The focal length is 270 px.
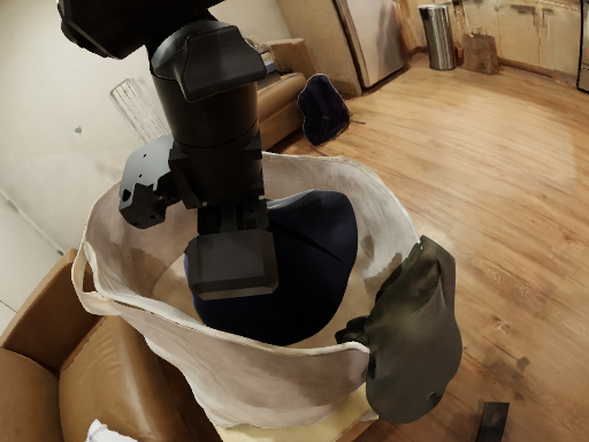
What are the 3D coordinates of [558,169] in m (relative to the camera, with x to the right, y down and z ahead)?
(1.415, -0.274, 0.969)

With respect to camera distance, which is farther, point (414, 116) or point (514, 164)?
point (414, 116)

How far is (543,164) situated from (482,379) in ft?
3.854

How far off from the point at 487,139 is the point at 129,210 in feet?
5.776

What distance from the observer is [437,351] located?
23.5 centimetres

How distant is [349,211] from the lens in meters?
0.274

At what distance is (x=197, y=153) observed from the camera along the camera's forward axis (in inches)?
5.91

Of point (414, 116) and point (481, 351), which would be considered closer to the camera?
point (481, 351)

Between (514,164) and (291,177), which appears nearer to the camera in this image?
(291,177)

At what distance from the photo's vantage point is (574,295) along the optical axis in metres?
0.625

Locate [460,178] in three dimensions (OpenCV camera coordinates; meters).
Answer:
(0.841, -0.212, 1.205)

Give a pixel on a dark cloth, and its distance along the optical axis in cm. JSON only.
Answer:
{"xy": [421, 344], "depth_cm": 21.0}

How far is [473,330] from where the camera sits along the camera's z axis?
0.760 meters

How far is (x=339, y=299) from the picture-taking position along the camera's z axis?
0.239 meters

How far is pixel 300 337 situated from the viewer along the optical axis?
0.251 metres

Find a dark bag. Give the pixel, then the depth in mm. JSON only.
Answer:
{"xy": [316, 113], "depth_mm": 1726}

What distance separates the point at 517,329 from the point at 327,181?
0.898m

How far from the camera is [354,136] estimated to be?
5.784 feet

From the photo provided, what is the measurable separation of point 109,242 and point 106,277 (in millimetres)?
144
